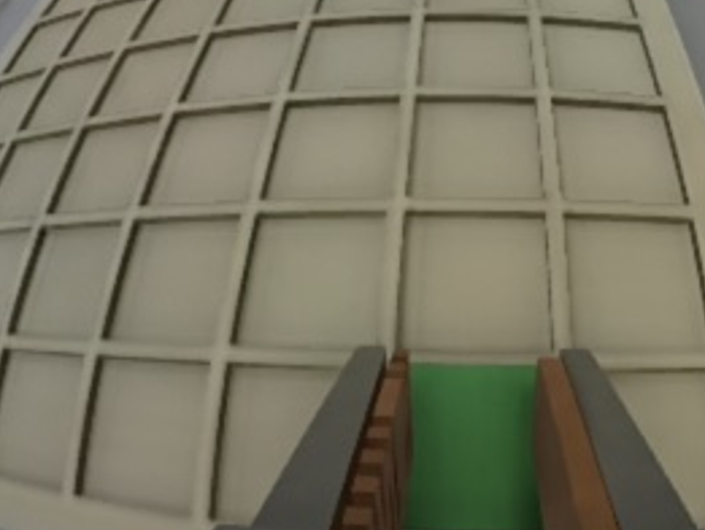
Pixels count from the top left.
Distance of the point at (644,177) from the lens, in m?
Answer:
Estimated at 0.095m.
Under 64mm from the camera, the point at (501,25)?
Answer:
no
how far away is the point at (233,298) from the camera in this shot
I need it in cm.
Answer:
Around 9.6cm.
